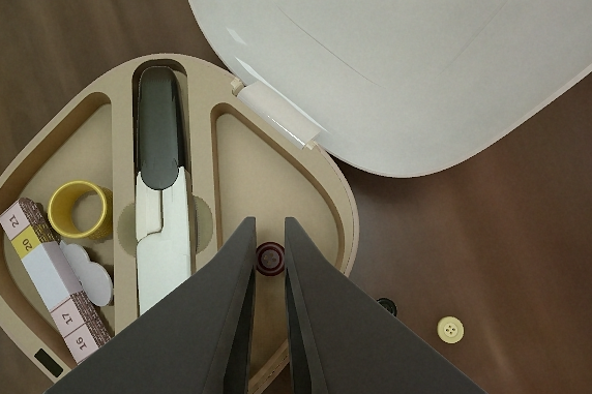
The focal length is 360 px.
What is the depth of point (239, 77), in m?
0.142
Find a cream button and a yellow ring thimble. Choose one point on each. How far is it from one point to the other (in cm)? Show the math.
Cream button: at (452, 337), depth ≈ 15.8 cm
Yellow ring thimble: at (63, 221), depth ≈ 12.8 cm
Offset in the image plane ≈ 16.0 cm
Depth offset = 15.8 - 12.8 = 3.0 cm
Straight-line distance = sqrt(offset in the image plane^2 + depth offset^2) = sqrt(16.0^2 + 3.0^2) = 16.3 cm
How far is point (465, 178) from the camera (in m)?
0.170
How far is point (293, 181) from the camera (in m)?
0.135
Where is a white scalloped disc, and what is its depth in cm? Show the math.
Location: (97, 294)
Edges: (74, 243), (108, 304)
Apparent size = sqrt((108 - 74)^2 + (304 - 243)^2) = 70 px
Physical size ≈ 2.4 cm
Depth = focal length * physical size / apparent size = 360 * 2.4 / 70 = 12.3 cm
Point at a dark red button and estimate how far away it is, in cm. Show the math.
Location: (277, 268)
Edges: (270, 241), (270, 276)
Apparent size = 276 - 241 = 35 px
Physical size ≈ 1.1 cm
Depth = focal length * physical size / apparent size = 360 * 1.1 / 35 = 11.3 cm
